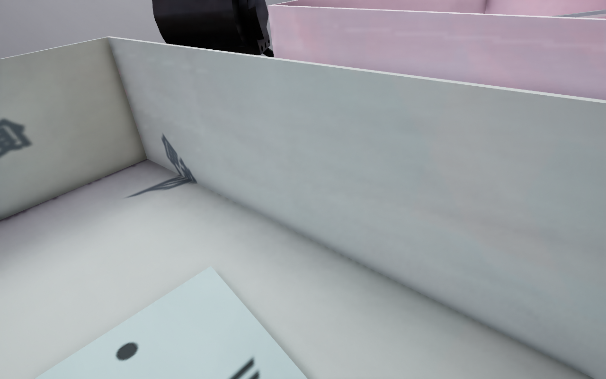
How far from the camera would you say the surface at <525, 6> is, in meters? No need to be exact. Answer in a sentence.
The depth of the surface at <525, 6> is 0.23 metres.
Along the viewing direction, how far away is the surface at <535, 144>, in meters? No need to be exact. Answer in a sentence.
The surface at <535, 144> appears at a camera distance of 0.07 metres.
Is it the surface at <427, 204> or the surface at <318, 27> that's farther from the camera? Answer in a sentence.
Checking the surface at <427, 204> against the surface at <318, 27>, the farther from the camera turns out to be the surface at <318, 27>.
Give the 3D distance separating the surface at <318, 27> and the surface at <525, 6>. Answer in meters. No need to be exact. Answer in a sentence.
The 3D distance between the surface at <318, 27> and the surface at <525, 6> comes to 0.16 metres.
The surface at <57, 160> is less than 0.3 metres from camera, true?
Yes.
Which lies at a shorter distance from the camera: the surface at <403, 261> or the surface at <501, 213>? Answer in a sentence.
Weighing the surface at <403, 261> against the surface at <501, 213> for camera distance, the nearer is the surface at <501, 213>.
